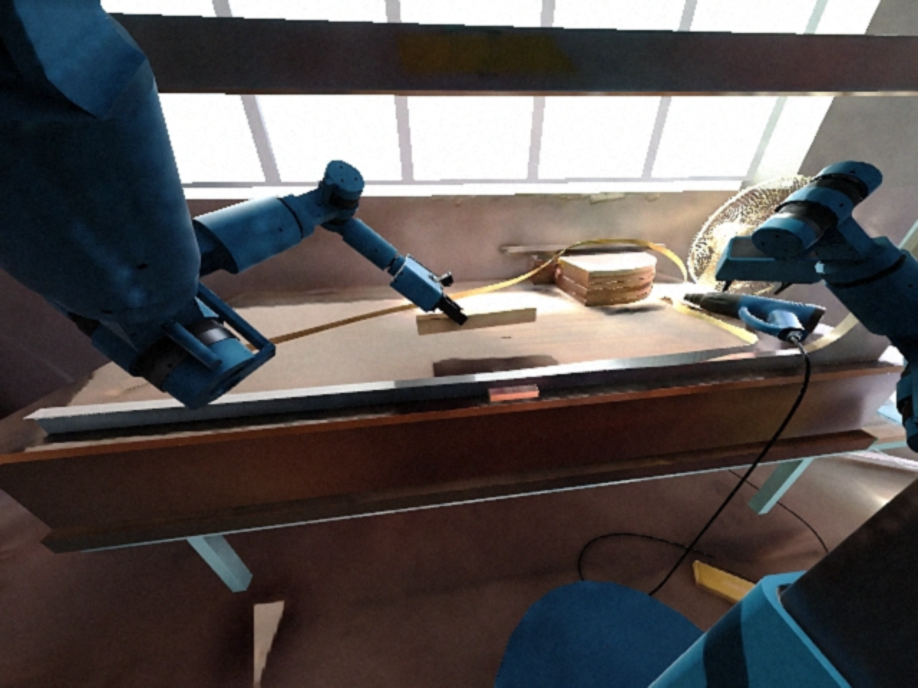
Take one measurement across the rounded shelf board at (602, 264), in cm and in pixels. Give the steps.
Physical size ~ 28.9 cm
Opposite edges: (566, 267), (655, 262)
Size in pixels = sqrt((655 - 566)**2 + (267 - 262)**2) = 89 px
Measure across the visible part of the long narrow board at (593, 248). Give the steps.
Physical size ~ 60.6 cm
Opposite edges: (499, 252), (648, 246)
Size in pixels = sqrt((648 - 499)**2 + (252 - 246)**2) = 149 px
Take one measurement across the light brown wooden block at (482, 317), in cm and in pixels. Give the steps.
Physical size ~ 25.5 cm
Opposite edges: (417, 325), (536, 311)
Size in pixels = sqrt((536 - 417)**2 + (325 - 311)**2) = 120 px
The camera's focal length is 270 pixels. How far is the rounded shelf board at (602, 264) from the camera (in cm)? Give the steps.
Depth = focal length * physical size / size in pixels = 270 * 28.9 / 89 = 87.7 cm
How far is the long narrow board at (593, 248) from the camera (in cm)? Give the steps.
Depth = focal length * physical size / size in pixels = 270 * 60.6 / 149 = 109.8 cm
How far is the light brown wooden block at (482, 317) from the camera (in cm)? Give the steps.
Depth = focal length * physical size / size in pixels = 270 * 25.5 / 120 = 57.4 cm
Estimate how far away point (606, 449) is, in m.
0.584
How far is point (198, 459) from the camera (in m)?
0.461
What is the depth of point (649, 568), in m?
0.934
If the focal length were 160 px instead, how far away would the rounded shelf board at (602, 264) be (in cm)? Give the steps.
Depth = focal length * physical size / size in pixels = 160 * 28.9 / 89 = 52.0 cm
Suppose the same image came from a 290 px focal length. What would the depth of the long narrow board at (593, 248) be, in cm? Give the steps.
Depth = focal length * physical size / size in pixels = 290 * 60.6 / 149 = 117.9 cm
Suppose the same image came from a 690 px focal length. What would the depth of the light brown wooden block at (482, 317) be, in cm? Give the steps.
Depth = focal length * physical size / size in pixels = 690 * 25.5 / 120 = 146.6 cm
